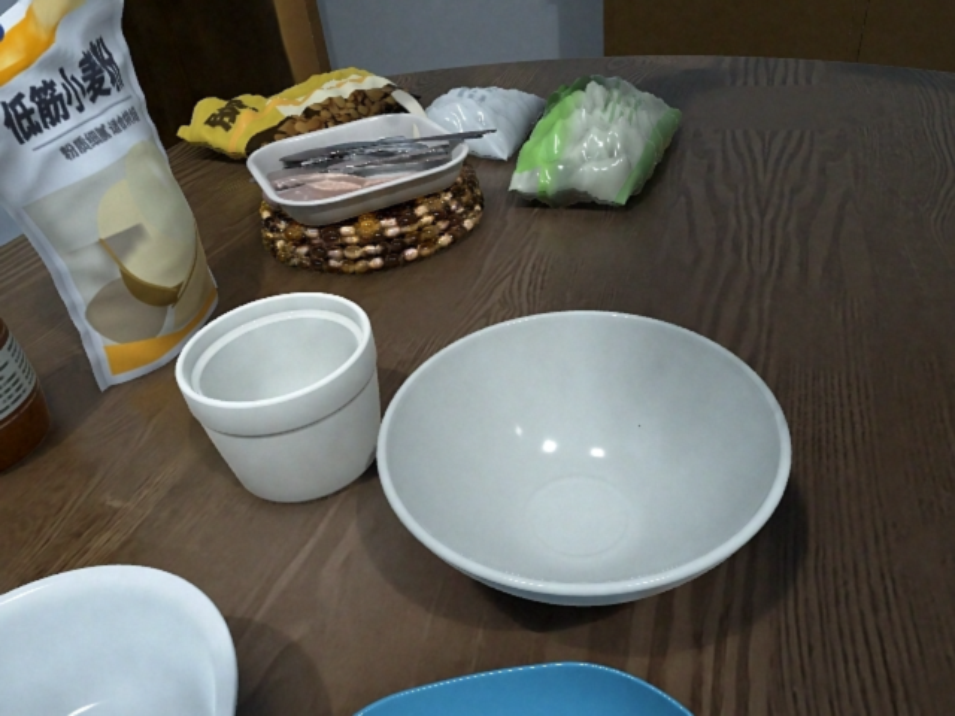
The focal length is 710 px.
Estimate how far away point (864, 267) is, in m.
0.427
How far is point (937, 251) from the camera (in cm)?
43.3
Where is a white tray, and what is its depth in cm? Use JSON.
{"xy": [417, 157], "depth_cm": 54.3}
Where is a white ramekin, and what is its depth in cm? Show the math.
Pixel: (302, 385)
Opposite edges: (248, 302), (341, 488)
Size in the image = sqrt((341 - 248)**2 + (488 - 302)**2) = 208 px
Real size ~ 10.0 cm
Distance = focal length * real size / size in the image = 710 * 10.0 / 208 = 34.1 cm
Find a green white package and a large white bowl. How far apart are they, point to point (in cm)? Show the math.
Green white package: at (608, 123), depth ~ 53.6 cm
Large white bowl: at (611, 494), depth ~ 29.5 cm
Offset across the image ~ 23.8 cm
Depth offset = 53.6 - 29.5 = 24.1 cm
Straight-line distance = sqrt(offset across the image**2 + depth offset**2) = sqrt(23.8**2 + 24.1**2) = 33.9 cm
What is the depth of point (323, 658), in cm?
25.9
